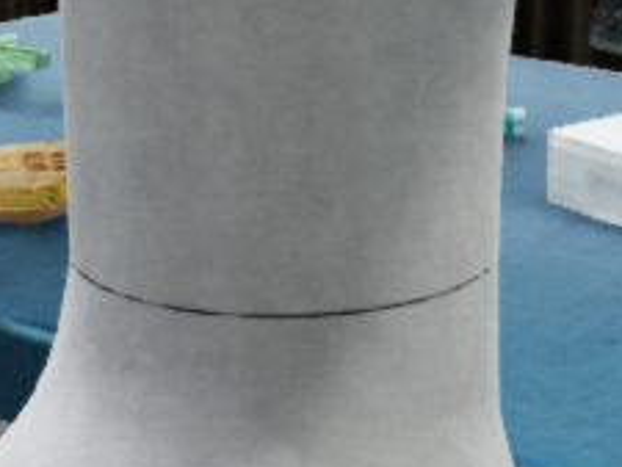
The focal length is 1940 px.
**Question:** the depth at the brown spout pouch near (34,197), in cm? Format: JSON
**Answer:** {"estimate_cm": 100.1}

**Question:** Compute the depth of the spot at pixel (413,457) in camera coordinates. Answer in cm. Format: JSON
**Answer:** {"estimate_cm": 46.9}

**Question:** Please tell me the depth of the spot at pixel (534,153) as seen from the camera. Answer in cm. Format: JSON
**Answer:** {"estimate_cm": 113.6}

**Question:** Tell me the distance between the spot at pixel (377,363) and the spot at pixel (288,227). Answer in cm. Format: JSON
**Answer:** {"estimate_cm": 4.0}

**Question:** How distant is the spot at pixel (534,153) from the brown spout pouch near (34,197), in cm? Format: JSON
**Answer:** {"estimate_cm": 30.5}

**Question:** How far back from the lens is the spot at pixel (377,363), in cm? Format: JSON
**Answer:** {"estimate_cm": 46.0}

